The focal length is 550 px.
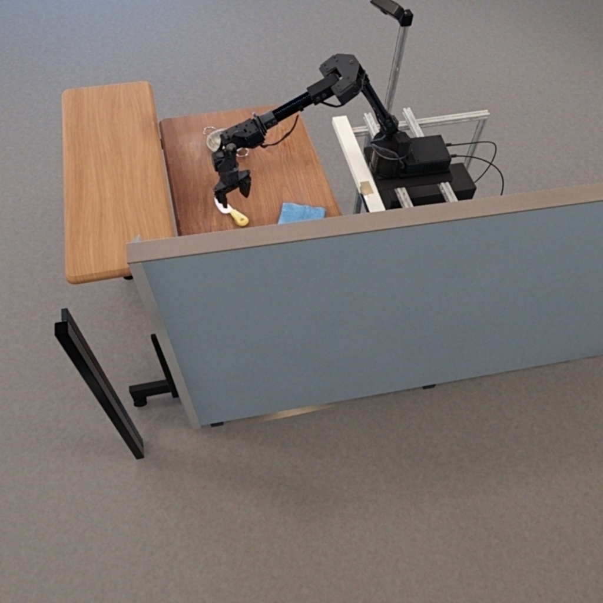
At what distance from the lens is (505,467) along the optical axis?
1.638 m

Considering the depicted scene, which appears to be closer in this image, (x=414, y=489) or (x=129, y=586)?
(x=129, y=586)

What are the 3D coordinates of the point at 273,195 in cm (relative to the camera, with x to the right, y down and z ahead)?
(-6.9, -26.3, 137.6)

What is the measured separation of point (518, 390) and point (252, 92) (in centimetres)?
173.7

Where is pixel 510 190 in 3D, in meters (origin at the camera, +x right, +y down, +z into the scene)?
(0.856, -0.455, 2.275)

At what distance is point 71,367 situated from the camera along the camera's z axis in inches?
69.23

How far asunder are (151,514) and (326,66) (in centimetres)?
122.6

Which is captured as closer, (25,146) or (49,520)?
(49,520)

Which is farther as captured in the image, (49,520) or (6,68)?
(6,68)

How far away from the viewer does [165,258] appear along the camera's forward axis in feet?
3.225

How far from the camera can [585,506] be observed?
1.587 m

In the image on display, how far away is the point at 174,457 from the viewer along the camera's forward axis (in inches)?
63.57

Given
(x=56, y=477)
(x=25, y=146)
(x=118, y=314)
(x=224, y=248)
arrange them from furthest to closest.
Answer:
1. (x=25, y=146)
2. (x=118, y=314)
3. (x=56, y=477)
4. (x=224, y=248)

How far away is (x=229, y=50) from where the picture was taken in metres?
2.727

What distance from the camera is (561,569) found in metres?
1.491

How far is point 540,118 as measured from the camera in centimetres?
254.1

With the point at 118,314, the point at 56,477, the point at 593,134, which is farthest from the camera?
the point at 593,134

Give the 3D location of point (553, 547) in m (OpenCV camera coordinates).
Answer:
(0.692, 0.674, 1.522)

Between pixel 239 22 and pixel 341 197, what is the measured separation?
1312mm

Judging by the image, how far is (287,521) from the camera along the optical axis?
1530 millimetres

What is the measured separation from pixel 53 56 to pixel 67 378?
1.737 m

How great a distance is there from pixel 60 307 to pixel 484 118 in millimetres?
1477

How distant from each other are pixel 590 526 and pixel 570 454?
7.97 inches
